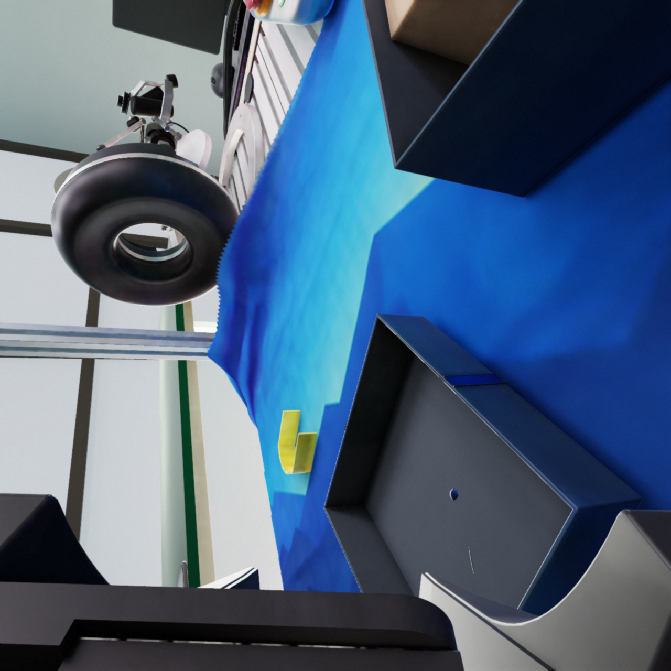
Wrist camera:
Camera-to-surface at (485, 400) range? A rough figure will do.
20 cm.
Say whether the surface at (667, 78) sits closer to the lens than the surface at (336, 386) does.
Yes.
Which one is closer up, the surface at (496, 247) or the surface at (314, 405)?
The surface at (496, 247).
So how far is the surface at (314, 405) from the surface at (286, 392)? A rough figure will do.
8 cm.
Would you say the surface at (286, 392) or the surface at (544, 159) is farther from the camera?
The surface at (286, 392).
